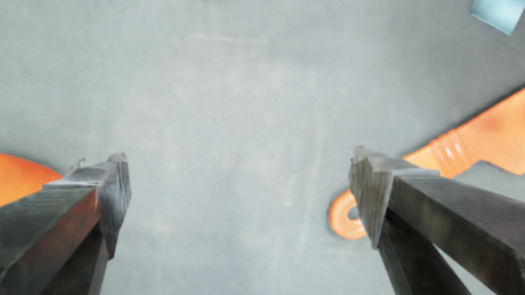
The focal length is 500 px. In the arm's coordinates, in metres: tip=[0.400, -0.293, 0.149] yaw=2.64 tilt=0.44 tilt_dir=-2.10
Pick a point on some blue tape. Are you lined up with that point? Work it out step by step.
Blue tape: pixel (500, 1)
Going straight down, the gripper lands at: (224, 125)
Error right in the picture ≈ 0.137 m
Error up in the picture ≈ 0.060 m
Picture right, in the arm's axes = (cos(yaw), sin(yaw)) = (cos(2.64), sin(2.64)) = (-0.877, 0.481)
Picture up, in the arm's axes = (-sin(yaw), cos(yaw)) = (-0.481, -0.877)
Move = error right × picture right + error up × picture up = 0.137 × (-0.877, 0.481) + 0.060 × (-0.481, -0.877) = (-0.149, 0.013) m
Goal = tip + move = (0.400, -0.293) + (-0.149, 0.013) = (0.251, -0.280) m
Length of the move = √((-0.149)² + 0.013²) = 0.150 m
Lined up (within 0.02 m)? 0.150 ≥ 0.02, so no
